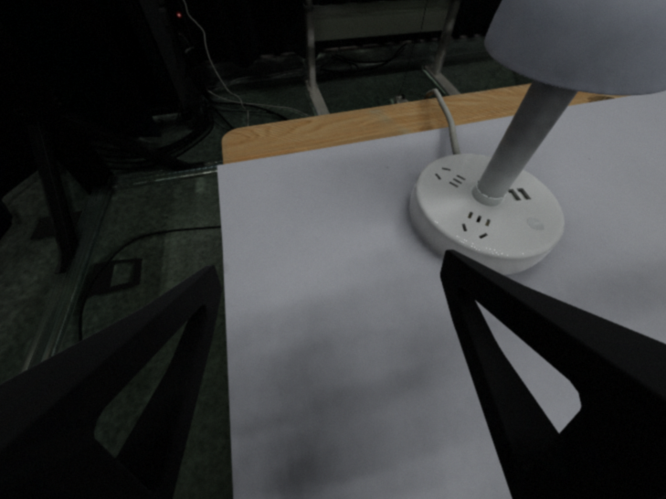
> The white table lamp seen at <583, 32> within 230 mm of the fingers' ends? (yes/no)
yes
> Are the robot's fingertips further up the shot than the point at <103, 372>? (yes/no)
yes
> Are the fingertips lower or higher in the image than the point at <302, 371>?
higher
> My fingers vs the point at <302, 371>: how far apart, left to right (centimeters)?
left 1.6 cm
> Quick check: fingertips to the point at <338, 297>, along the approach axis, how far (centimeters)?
approx. 6.0 cm
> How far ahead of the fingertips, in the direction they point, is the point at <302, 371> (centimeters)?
approx. 1.5 cm
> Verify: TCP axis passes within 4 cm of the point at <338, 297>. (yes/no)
no
